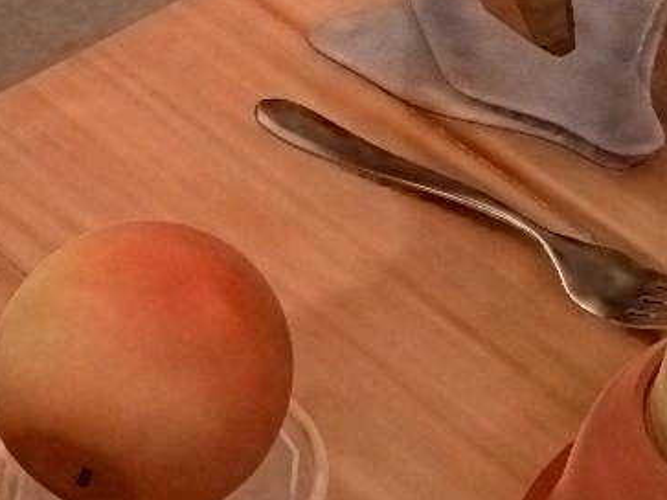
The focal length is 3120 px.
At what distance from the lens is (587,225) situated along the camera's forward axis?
102.1 cm

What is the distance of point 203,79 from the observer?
108.9 centimetres

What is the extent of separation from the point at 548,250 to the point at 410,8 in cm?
14.5

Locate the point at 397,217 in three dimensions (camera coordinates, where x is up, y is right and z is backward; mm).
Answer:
(11, 21, -1028)

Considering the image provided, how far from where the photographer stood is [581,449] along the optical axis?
0.871 metres

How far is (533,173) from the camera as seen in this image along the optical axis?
3.419 ft

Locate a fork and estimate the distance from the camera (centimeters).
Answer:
(607,296), 99.1 centimeters

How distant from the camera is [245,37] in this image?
3.628ft

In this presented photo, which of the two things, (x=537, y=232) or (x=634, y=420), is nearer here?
(x=634, y=420)

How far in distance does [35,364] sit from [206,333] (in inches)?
1.59

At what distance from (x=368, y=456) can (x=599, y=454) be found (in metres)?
0.106

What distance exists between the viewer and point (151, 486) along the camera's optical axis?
2.408ft

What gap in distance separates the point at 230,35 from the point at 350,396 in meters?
0.190

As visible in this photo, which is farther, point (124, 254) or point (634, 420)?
point (634, 420)

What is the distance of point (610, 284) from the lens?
995 millimetres

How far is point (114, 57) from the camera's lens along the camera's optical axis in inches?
43.33

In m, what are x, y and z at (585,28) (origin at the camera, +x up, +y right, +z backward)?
(0.078, 0.088, -1.090)

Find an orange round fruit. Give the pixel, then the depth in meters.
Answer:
[166, 423], 0.726 meters
